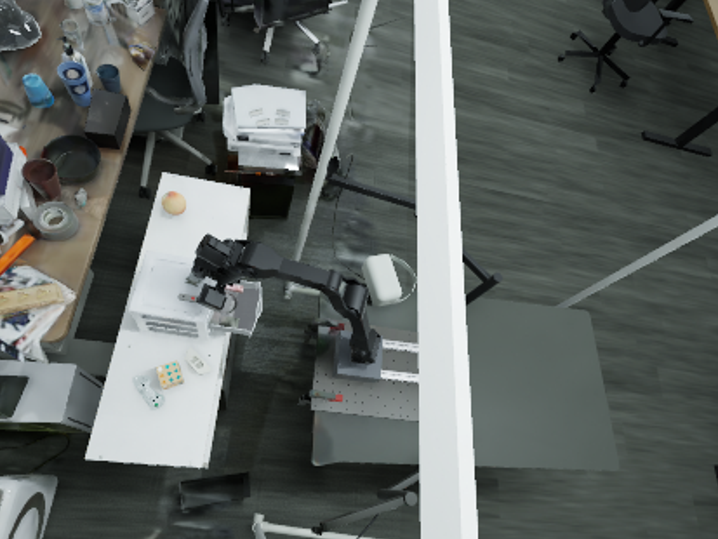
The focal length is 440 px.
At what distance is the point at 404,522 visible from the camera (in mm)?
2003

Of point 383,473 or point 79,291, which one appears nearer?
point 79,291

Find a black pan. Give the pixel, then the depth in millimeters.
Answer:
[77, 164], 1506 millimeters

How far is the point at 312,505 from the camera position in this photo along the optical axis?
1.933 metres

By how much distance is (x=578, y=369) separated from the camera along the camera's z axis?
167.0 cm

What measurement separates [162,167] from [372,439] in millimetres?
1919

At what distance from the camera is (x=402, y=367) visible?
4.835ft

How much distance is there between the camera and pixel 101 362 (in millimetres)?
1935

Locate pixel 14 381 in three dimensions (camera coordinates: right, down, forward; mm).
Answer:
(-1204, 393, 1487)

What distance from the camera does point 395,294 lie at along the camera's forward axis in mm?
1498

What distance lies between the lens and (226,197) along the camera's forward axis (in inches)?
59.90

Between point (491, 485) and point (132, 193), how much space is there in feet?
7.864

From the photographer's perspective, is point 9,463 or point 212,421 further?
point 9,463

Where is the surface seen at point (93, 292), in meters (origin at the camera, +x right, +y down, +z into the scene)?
(-1.276, 0.115, 2.077)

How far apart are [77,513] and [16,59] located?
1.755 m

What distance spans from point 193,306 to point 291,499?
121.3 centimetres

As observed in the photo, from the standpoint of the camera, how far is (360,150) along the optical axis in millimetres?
2874

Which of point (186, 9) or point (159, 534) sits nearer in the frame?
point (159, 534)
